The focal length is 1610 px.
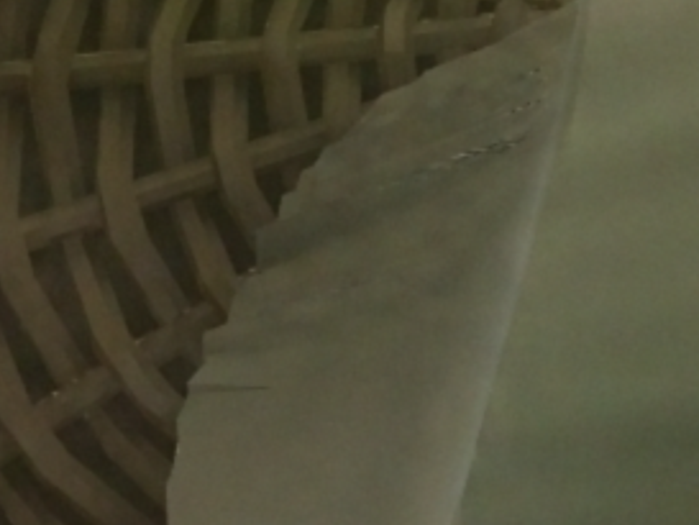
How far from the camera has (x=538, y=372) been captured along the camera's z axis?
0.057 metres

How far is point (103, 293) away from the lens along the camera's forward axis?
0.136 metres

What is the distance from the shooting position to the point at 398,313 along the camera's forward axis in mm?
91

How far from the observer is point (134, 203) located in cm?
13.5

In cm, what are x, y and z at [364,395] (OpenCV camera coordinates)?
(0.1, 0.7, 8.8)

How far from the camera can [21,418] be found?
0.440 ft

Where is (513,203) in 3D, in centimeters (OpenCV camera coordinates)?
(0.9, -0.3, 8.9)

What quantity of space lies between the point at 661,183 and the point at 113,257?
0.089m

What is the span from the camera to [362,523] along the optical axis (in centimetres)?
8.2

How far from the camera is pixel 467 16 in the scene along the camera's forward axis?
0.133 m

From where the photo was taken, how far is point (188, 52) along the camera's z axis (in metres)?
0.136

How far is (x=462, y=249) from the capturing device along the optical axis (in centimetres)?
9.1

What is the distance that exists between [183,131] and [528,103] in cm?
4.3

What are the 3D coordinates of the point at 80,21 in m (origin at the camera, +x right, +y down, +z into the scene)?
(-0.022, -0.020, 0.138)
